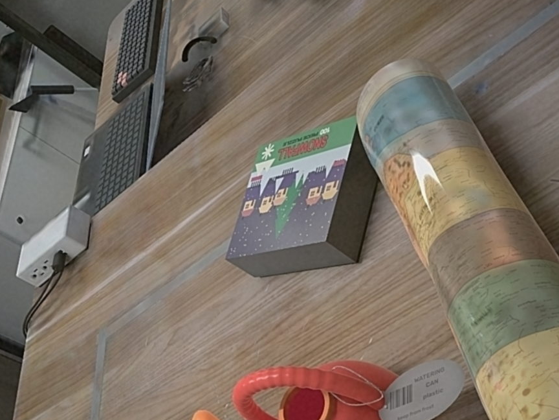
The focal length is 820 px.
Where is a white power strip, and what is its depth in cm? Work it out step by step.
Position in the image: (57, 237)
Edges: (19, 277), (90, 216)
Size in pixels = √((90 − 19)² + (277 − 216)²) = 94 px
True size ≈ 15.6 cm
Distance = focal length × true size / size in pixels = 820 × 15.6 / 94 = 136.1 cm
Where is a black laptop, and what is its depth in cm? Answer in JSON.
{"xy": [109, 153], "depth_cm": 150.5}
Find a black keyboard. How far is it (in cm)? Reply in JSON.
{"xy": [145, 23], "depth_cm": 164.6}
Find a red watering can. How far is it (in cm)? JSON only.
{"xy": [376, 411], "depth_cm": 64.8}
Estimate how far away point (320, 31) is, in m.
1.080
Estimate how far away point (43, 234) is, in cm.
134.5
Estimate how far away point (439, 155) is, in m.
0.671
